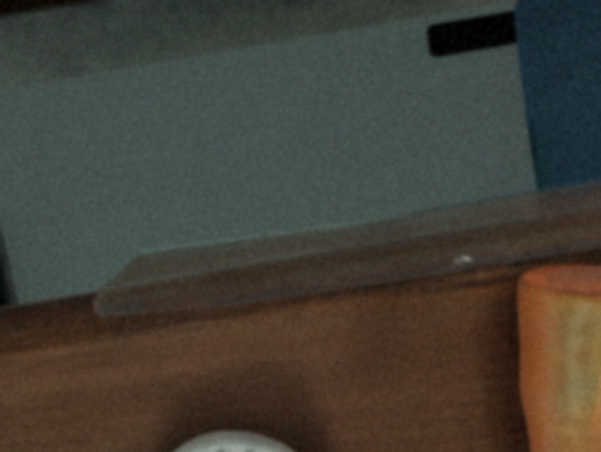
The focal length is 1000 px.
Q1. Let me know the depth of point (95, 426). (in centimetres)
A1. About 25.1cm.

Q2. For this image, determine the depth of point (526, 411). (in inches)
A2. I'd estimate 9.6in.

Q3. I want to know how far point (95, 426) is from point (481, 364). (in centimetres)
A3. I'd say 10.0cm.

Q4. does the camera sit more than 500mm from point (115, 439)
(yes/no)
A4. No

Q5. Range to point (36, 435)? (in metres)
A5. It's about 0.251m away.

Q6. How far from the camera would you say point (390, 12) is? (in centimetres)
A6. About 88.6cm.

